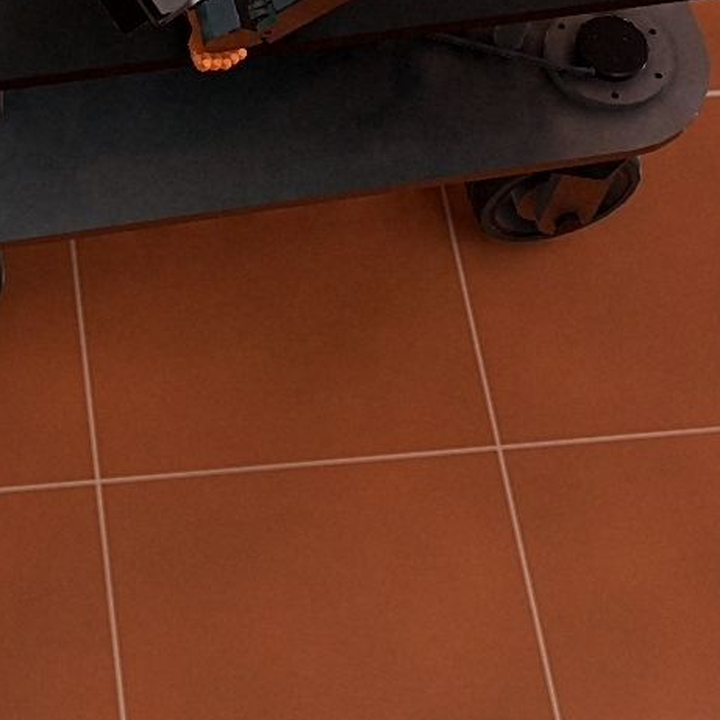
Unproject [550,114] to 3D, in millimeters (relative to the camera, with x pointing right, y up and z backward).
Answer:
(127, 164, -1206)

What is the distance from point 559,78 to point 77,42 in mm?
380

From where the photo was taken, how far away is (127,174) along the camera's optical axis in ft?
3.722

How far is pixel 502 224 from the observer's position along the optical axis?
1377 mm

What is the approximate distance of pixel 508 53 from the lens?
121.0 cm

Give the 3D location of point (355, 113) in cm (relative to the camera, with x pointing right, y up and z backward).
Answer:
(-0.3, 16.4, -118.3)

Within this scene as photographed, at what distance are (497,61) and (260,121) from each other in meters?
0.172

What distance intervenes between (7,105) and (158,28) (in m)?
0.205

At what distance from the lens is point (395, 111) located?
1.188m

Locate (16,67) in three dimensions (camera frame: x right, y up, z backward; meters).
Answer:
(-0.186, 0.159, -0.951)

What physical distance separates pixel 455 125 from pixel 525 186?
0.161 meters

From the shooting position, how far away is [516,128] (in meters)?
1.197

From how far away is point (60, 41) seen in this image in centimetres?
96.3

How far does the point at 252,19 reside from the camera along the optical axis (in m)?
0.955

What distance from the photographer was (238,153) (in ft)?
3.787

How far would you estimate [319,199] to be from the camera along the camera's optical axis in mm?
1154
